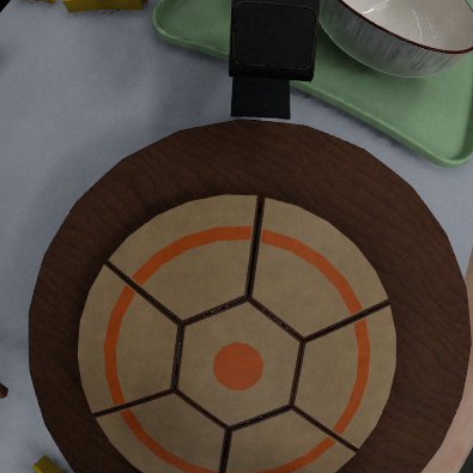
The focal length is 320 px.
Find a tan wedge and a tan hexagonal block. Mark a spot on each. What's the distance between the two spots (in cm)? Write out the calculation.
Tan wedge: pixel (194, 442), depth ≈ 11.3 cm
Tan hexagonal block: pixel (224, 368), depth ≈ 11.3 cm
Gap in the image plane ≈ 3.3 cm
Depth gap = 11.3 - 11.3 = 0.0 cm
Distance = √(gap in the image plane² + depth gap²) = √(3.3² + 0.0²) = 3.3 cm
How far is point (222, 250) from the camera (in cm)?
11.4
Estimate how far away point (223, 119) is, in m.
0.185
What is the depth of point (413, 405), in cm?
12.3
